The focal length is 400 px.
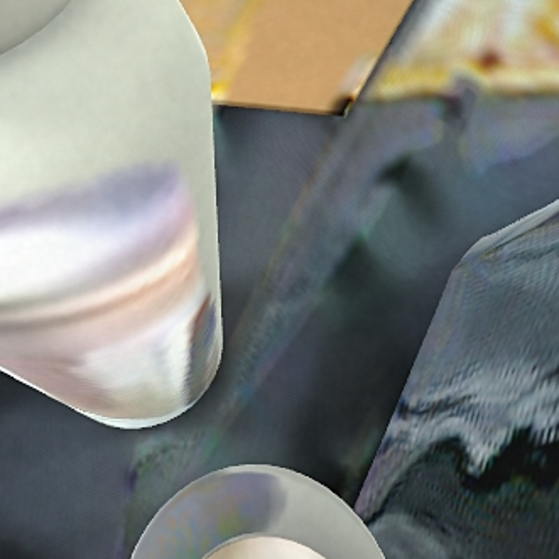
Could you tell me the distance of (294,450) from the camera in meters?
0.198

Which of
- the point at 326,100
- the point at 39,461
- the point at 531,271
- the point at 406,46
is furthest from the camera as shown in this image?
the point at 406,46

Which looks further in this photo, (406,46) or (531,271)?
(406,46)

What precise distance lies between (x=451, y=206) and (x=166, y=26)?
0.830 feet

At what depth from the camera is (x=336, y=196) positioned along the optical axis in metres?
0.281

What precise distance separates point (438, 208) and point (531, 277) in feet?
0.293

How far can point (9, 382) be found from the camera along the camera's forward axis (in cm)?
19.4

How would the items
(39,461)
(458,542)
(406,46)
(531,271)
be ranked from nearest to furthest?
(458,542) → (39,461) → (531,271) → (406,46)

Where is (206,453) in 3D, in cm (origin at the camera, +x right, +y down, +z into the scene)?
(-3.8, 8.9, 19.1)

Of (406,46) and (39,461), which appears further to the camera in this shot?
(406,46)

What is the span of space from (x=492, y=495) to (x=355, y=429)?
70 mm

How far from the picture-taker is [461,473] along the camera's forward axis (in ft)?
0.515

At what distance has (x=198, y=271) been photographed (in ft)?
0.351

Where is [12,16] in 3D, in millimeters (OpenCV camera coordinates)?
(-35, -34, 50)

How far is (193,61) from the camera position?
0.252 feet

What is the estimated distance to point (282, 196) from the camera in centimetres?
27.6

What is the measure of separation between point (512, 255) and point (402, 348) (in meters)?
0.069

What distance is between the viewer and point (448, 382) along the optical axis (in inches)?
7.06

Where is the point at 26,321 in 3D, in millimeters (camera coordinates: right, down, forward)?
(-49, 8, 70)

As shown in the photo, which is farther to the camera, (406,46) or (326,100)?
(406,46)

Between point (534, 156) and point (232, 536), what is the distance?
32.8 centimetres

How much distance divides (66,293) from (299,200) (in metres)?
0.220

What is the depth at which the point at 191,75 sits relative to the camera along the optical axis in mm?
75
